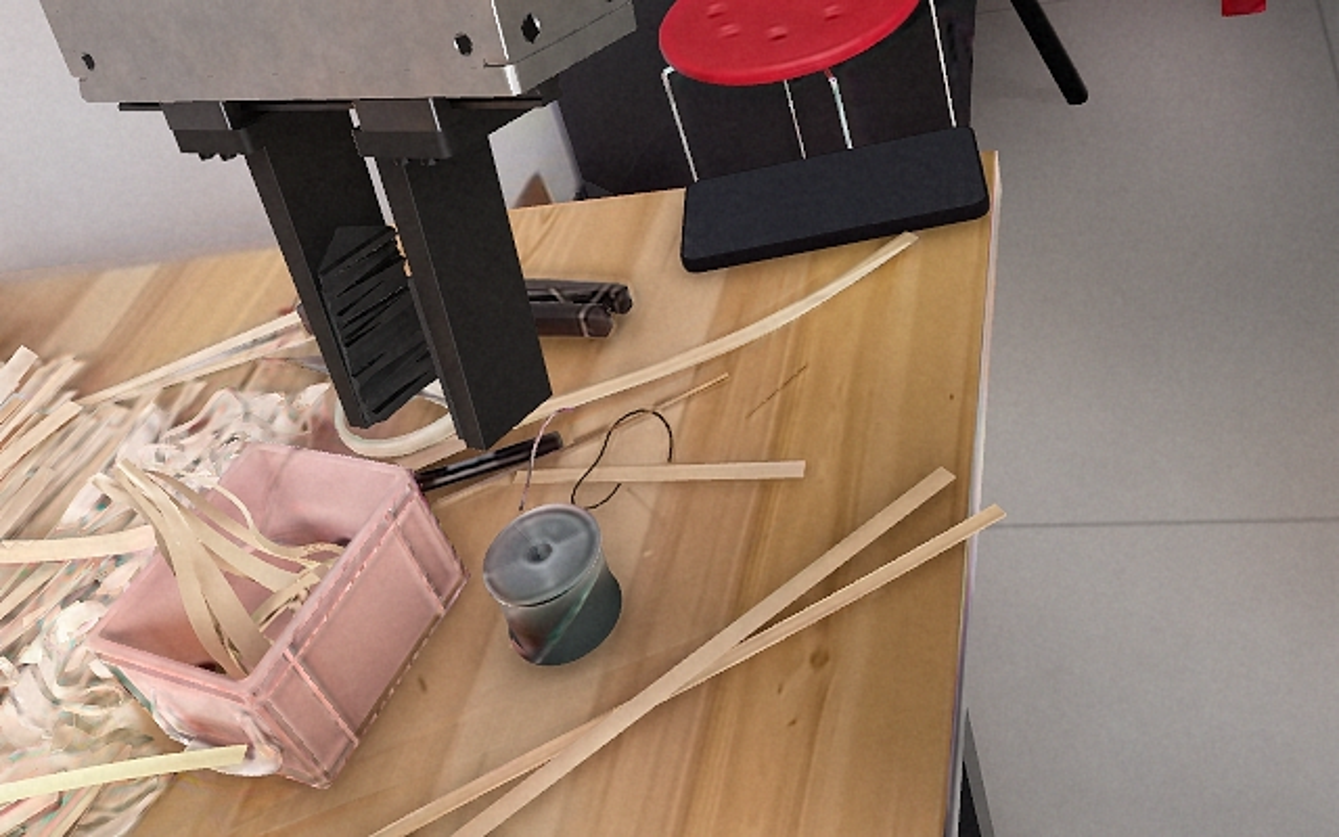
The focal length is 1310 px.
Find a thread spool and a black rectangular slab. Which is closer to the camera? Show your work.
Thread spool: pixel (572, 576), depth ~ 48.5 cm
Black rectangular slab: pixel (814, 191), depth ~ 67.9 cm
Comparison: 48.5 < 67.9
Closer to the camera: thread spool
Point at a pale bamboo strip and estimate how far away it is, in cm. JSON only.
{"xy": [99, 775], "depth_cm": 49.6}
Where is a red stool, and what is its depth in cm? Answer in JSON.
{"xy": [685, 36], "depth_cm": 155.4}
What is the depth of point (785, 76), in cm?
143.7
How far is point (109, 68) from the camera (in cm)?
31.2
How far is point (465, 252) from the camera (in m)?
0.307
